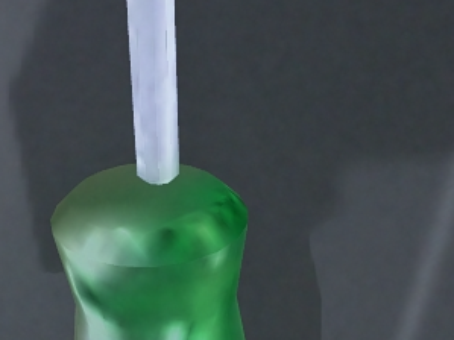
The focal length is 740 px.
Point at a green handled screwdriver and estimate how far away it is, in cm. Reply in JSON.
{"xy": [143, 243], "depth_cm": 9.1}
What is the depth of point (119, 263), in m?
0.091
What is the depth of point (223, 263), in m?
0.095
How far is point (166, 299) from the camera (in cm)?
9.4
